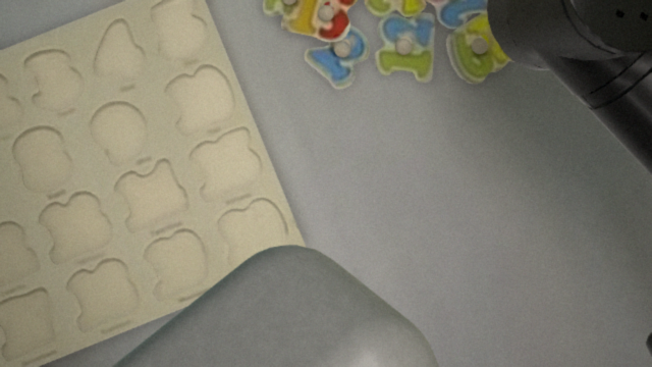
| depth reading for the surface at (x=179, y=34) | 1.51 meters |
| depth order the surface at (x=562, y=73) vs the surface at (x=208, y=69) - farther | the surface at (x=208, y=69) |
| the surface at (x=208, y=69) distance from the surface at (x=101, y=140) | 0.09 meters |
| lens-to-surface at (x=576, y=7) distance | 1.15 meters |
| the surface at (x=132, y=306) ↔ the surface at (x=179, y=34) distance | 0.20 meters |
